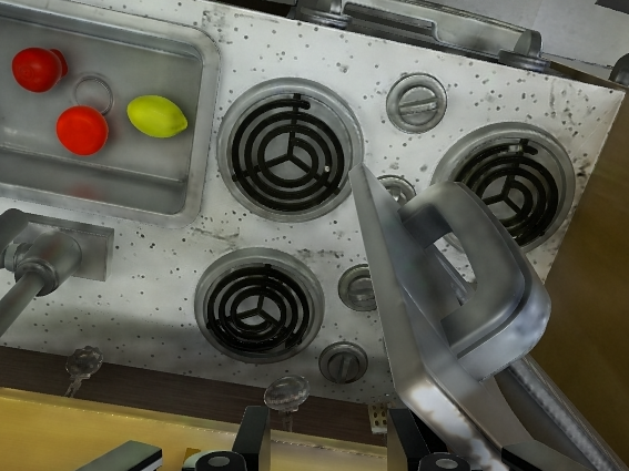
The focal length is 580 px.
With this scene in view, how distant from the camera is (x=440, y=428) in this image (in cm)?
14.1

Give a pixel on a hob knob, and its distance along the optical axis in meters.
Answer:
(340,369), 0.622 meters

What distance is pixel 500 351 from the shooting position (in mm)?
172

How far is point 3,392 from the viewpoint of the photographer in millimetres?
345

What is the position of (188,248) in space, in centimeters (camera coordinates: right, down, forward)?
(-12.6, 1.3, 57.7)

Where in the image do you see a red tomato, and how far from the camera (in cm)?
(82,123), 55.1 cm

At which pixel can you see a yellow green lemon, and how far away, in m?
[158, 114], 0.548 m

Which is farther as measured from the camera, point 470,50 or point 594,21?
point 594,21

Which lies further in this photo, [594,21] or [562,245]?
[594,21]

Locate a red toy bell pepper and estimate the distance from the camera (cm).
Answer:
(29, 69), 52.0 cm

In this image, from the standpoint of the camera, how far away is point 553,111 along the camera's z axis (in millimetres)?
527

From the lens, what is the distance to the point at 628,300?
463 millimetres

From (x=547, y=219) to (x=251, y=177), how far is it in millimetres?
280

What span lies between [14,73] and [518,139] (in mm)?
461

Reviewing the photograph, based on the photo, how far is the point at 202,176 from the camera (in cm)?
54.2

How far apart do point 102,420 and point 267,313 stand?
26.6 cm

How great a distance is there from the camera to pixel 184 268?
0.586 m

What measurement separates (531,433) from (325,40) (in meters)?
0.367

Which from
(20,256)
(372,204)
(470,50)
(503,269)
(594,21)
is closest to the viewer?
(503,269)

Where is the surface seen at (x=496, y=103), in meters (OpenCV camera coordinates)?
(0.163, -0.118, 0.523)

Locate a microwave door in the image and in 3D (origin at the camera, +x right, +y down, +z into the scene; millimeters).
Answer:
(472, 336), at (47, 30, 173)

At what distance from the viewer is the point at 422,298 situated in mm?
190
